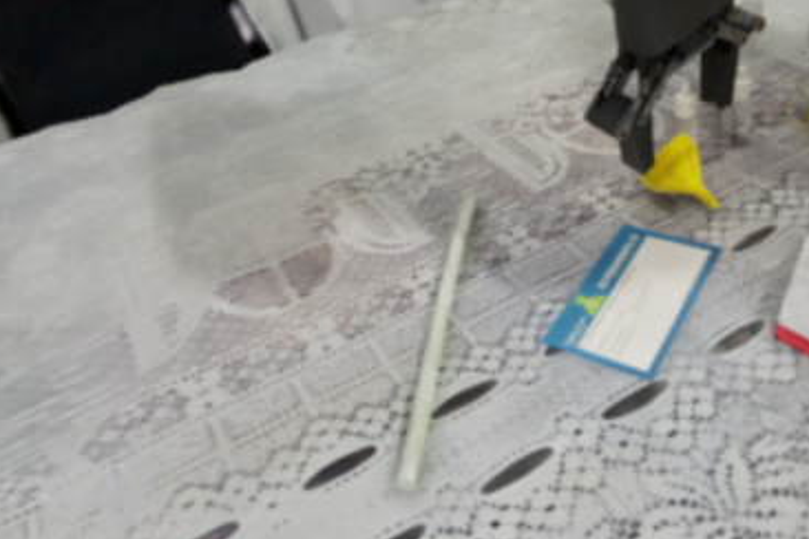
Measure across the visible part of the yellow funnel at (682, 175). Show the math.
Real size ≈ 6.3 cm
Opposite edges: (659, 152), (713, 207)
Apparent size = sqrt((713 - 659)^2 + (207 - 152)^2) = 77 px
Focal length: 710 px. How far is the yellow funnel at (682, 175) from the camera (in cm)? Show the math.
Distance from the camera = focal length * real size / apparent size = 710 * 6.3 / 77 = 58.1 cm
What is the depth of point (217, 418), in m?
0.473
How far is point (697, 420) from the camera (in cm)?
42.4
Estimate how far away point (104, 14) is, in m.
1.001
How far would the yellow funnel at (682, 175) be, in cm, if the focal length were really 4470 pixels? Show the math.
Distance from the camera = focal length * real size / apparent size = 4470 * 6.3 / 77 = 365.7 cm
